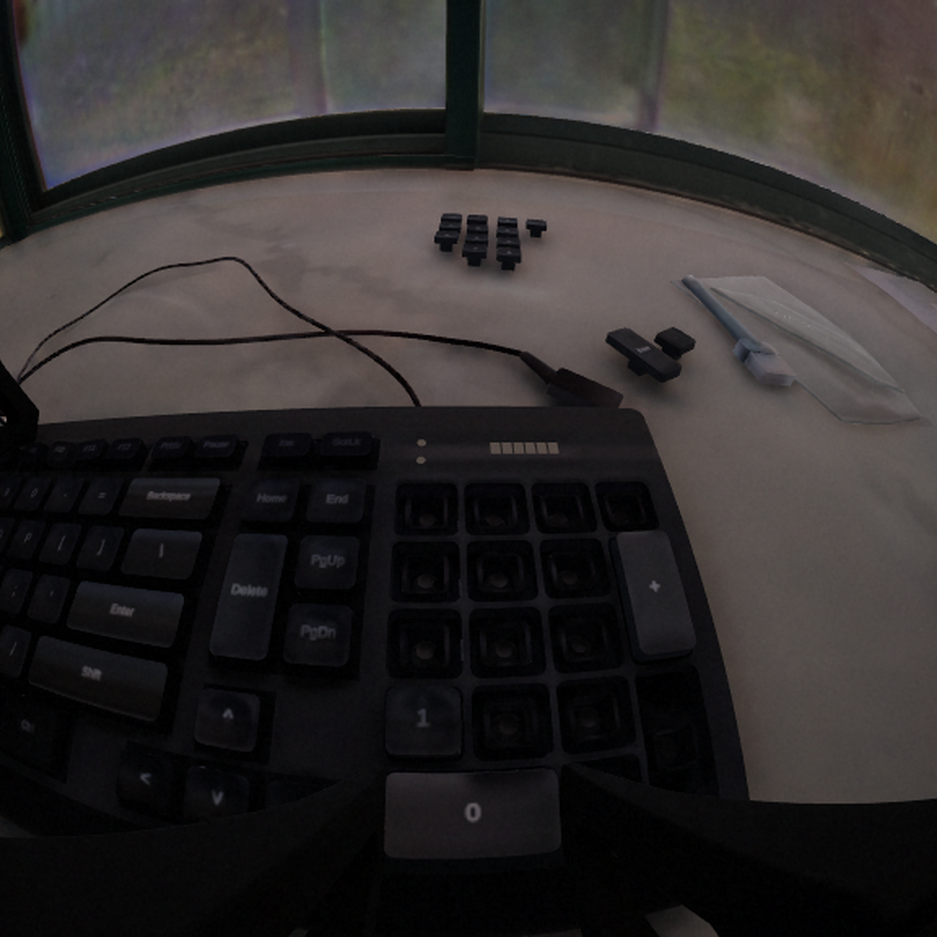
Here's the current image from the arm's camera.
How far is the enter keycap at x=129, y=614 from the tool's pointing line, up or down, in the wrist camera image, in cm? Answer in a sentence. In the eye-in-hand camera, the up/down gap between the gripper's aim and the enter keycap at x=129, y=614 is 2.9 centimetres up.
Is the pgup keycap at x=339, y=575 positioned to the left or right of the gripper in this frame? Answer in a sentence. The pgup keycap at x=339, y=575 lies to the gripper's left.
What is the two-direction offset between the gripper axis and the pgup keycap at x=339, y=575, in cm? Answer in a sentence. The in-plane displacement from the gripper axis to the pgup keycap at x=339, y=575 amounts to 3.2 centimetres to the left and 4.2 centimetres up.
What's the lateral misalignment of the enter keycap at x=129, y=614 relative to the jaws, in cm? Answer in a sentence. The horizontal offset in the image from the tool tip to the enter keycap at x=129, y=614 is 8.9 centimetres to the left.
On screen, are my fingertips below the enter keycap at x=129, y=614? Yes.
